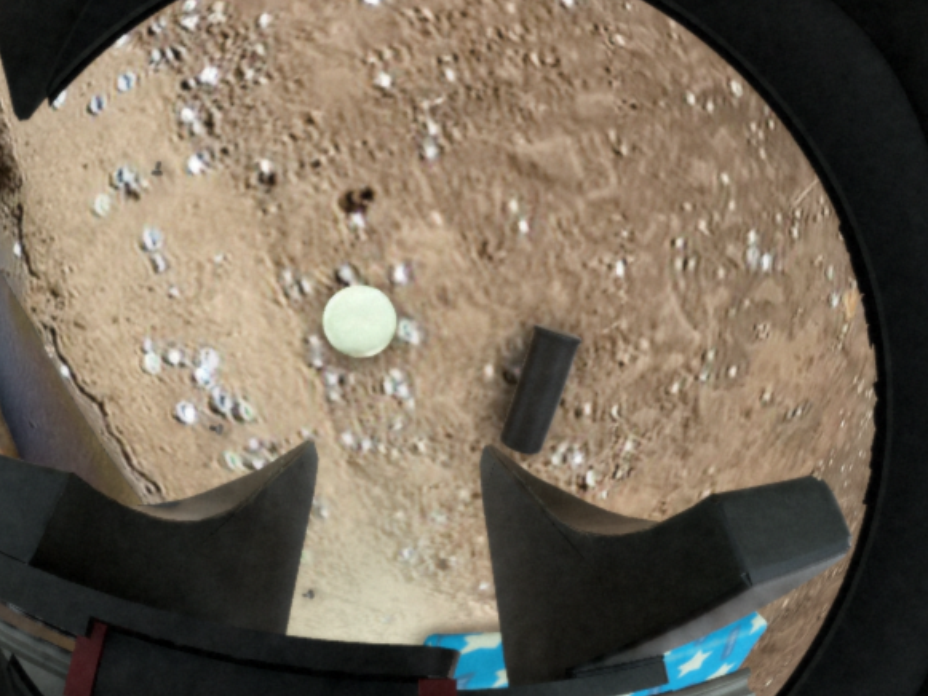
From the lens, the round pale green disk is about 21.3cm away.
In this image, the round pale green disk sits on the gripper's left.
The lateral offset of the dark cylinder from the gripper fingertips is 6.6cm to the right.
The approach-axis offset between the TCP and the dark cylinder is 5.6cm.
